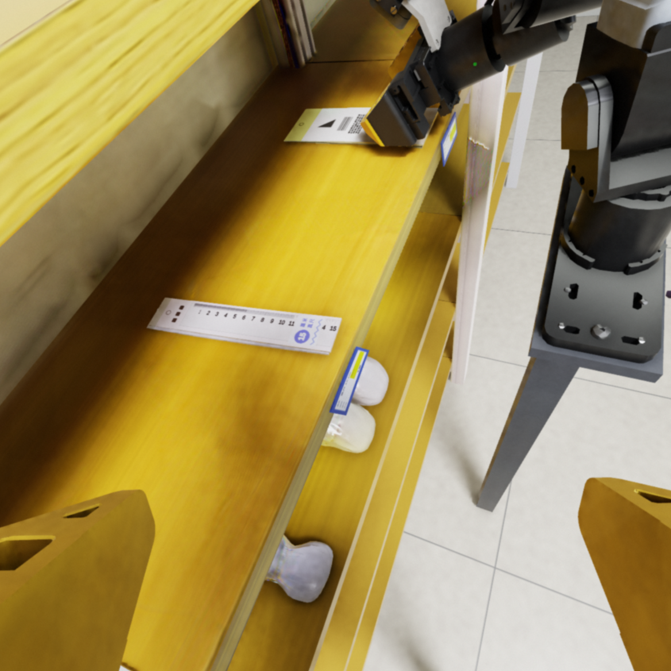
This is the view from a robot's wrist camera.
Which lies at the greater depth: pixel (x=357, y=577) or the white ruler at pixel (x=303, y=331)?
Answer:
pixel (x=357, y=577)
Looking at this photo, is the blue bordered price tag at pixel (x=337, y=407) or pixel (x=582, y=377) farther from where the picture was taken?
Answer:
pixel (x=582, y=377)
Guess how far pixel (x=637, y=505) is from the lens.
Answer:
72 millimetres
